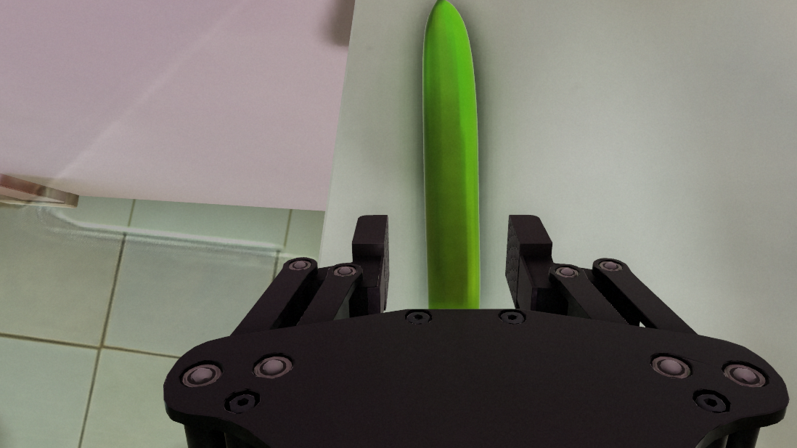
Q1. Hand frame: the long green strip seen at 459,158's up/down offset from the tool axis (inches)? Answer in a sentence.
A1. The tool-frame vertical offset from the gripper line to the long green strip seen at 459,158 comes out to 0.4 inches up.

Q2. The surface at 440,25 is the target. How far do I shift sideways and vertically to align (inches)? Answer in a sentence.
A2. To face the surface at 440,25 head-on, the hand should translate 0.0 inches left and 2.1 inches up.

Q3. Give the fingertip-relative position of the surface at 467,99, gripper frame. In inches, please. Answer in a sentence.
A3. From the current fingertip position, the surface at 467,99 is reached by moving 0.3 inches right, 1.1 inches up and 2.4 inches forward.

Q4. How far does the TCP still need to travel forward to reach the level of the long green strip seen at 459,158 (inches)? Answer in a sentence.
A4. The axial distance from the jaws to the long green strip seen at 459,158 is 1.9 inches.

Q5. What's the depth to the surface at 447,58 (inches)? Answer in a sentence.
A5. The scene depth at the surface at 447,58 is 7.8 inches.

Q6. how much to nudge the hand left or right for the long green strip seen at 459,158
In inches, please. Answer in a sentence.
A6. The left/right displacement of the long green strip seen at 459,158 relative to the tool tip is 0.2 inches right.

